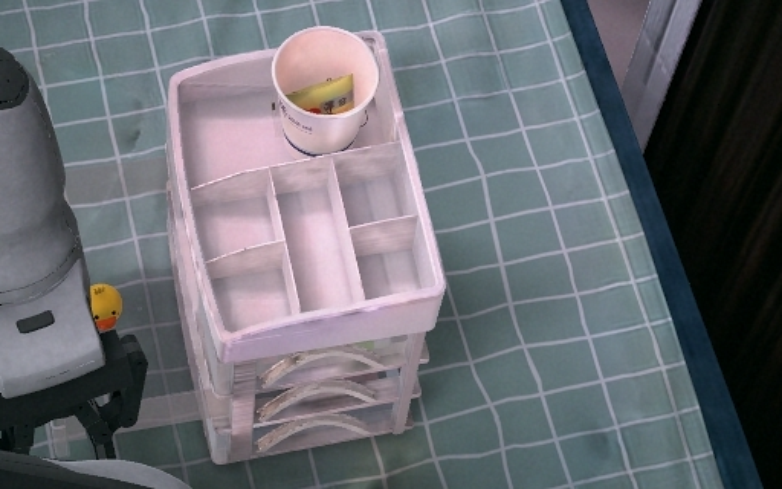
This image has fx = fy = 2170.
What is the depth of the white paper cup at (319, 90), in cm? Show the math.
True size ≈ 7.2 cm
Edges: (278, 99), (379, 79)
Size in pixels = √((379 - 278)² + (99 - 79)²) = 103 px
Distance = focal length · true size / size in pixels = 2170 · 7.2 / 103 = 151.7 cm
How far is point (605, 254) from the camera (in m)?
1.769
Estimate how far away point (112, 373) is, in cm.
128.1
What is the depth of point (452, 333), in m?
1.724
